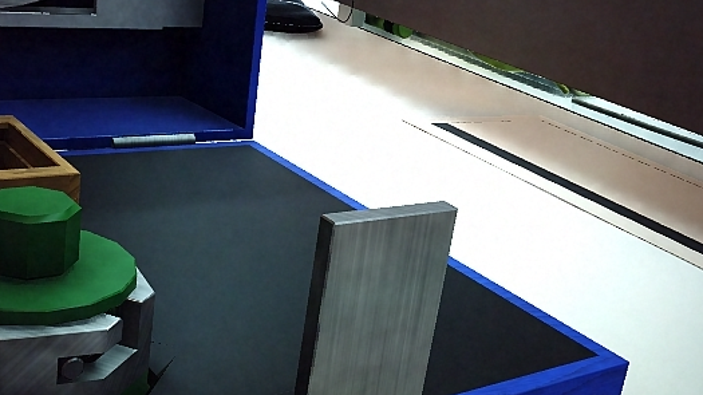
Operator: Which one is less deep in the scene, the cap @ (19,232) or point (504,232)?
Robot: the cap @ (19,232)
Operator: Do you think point (482,386) or point (639,334) is closer to the camera?
Robot: point (482,386)
Operator: Depth of point (591,346) from the viewer? (Unit: cm)
Robot: 23.2 centimeters
Operator: How far into the scene is point (241,122), counting from the camera? (Unit: cm)
Robot: 34.9 centimeters
Operator: Does point (95,366) lie beyond 22 centimeters of the camera? (yes/no)
Robot: no
Operator: Can you measure point (359,15) to the cap @ (19,232)? (Unit: cm)
Robot: 75.7 centimeters
